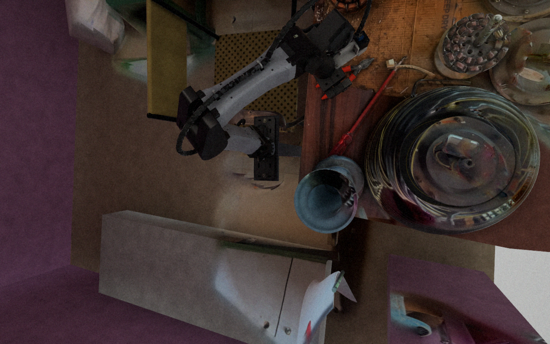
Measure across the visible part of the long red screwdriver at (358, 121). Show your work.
True size ≈ 32.3 cm
Opposite edges: (327, 165), (397, 69)
Size in the image = √((397 − 327)² + (165 − 69)²) = 119 px
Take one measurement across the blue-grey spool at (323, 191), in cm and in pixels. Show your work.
True size ≈ 14.1 cm
Opposite edges: (298, 183), (357, 202)
Size in the image = √((357 − 298)² + (202 − 183)²) = 62 px
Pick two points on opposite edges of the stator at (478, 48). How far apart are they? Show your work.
True size ≈ 12.9 cm
Opposite edges: (460, 19), (491, 67)
Size in the image = √((491 − 460)² + (67 − 19)²) = 57 px
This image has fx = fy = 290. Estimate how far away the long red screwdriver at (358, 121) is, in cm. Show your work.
Depth = focal length × true size / size in the image = 290 × 32.3 / 119 = 78.7 cm
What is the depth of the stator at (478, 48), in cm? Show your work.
Depth = focal length × true size / size in the image = 290 × 12.9 / 57 = 65.6 cm
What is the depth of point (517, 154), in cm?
63.7
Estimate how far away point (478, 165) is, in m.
0.640
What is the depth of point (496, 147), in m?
0.643
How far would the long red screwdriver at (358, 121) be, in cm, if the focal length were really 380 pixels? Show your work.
Depth = focal length × true size / size in the image = 380 × 32.3 / 119 = 103.1 cm
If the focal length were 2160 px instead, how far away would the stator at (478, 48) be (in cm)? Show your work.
Depth = focal length × true size / size in the image = 2160 × 12.9 / 57 = 488.8 cm
